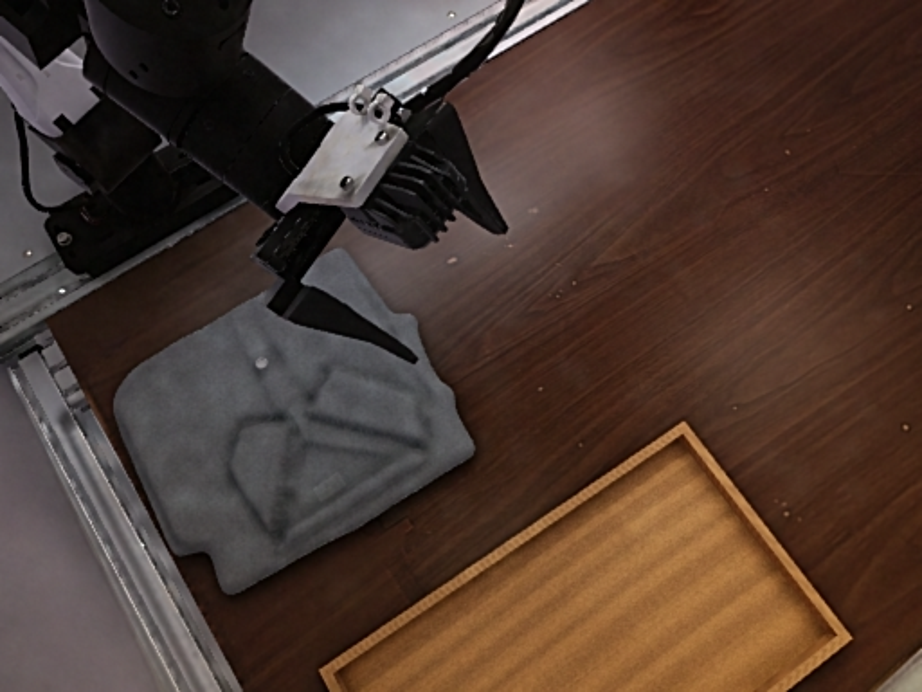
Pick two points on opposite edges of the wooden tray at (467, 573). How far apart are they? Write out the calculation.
True size ~ 36.4 cm
Edges: (322, 673), (683, 427)
Size in pixels = sqrt((683 - 322)**2 + (673 - 427)**2) = 437 px
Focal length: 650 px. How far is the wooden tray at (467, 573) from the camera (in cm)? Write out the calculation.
Depth = focal length * true size / size in pixels = 650 * 36.4 / 437 = 54.1 cm
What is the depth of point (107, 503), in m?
0.624
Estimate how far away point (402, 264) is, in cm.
66.1
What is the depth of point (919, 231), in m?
0.665
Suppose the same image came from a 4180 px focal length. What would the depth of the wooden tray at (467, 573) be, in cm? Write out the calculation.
Depth = focal length * true size / size in pixels = 4180 * 36.4 / 437 = 348.2 cm
